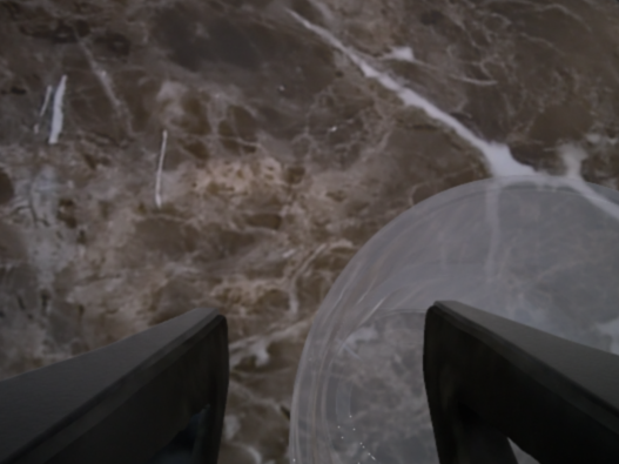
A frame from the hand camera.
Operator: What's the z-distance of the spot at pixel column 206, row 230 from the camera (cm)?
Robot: 17.4 centimeters.
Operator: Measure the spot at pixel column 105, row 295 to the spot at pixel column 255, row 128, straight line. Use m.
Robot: 0.076 meters.
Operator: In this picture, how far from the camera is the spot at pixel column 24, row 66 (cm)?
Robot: 18.5 centimeters.
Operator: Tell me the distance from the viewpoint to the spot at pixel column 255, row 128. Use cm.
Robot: 18.6 centimeters.
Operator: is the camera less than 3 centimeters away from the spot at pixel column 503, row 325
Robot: No.
